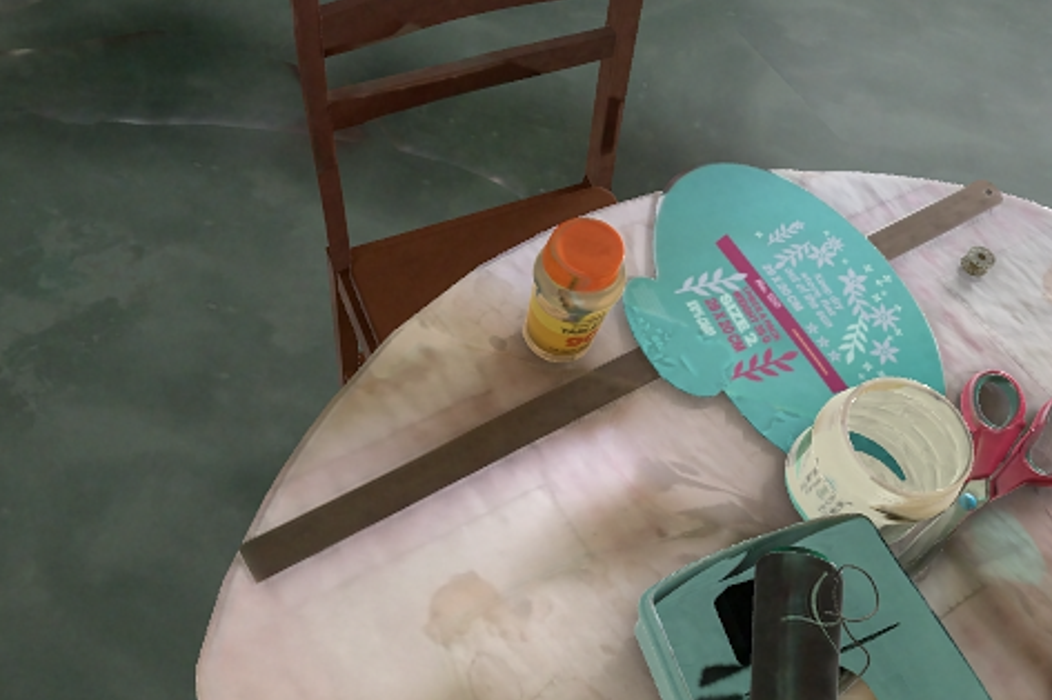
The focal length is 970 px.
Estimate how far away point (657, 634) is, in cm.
53.6
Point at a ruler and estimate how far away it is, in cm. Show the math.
Pixel: (445, 472)
Opposite edges: (247, 564), (651, 362)
Size in pixels = √((651 − 247)² + (564 − 362)²) = 452 px
True size ≈ 30.4 cm
Depth = focal length × true size ÷ size in pixels = 970 × 30.4 ÷ 452 = 65.2 cm
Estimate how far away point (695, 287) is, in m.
0.718
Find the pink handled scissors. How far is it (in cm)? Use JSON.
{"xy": [939, 534], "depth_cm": 63.0}
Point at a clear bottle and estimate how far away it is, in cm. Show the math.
Pixel: (550, 318)
Opposite edges: (529, 300), (605, 315)
Size in pixels = √((605 − 529)² + (315 − 300)²) = 77 px
True size ≈ 5.0 cm
Depth = focal length × true size ÷ size in pixels = 970 × 5.0 ÷ 77 = 63.0 cm
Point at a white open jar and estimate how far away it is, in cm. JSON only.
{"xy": [828, 481], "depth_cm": 58.9}
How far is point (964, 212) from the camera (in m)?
0.775
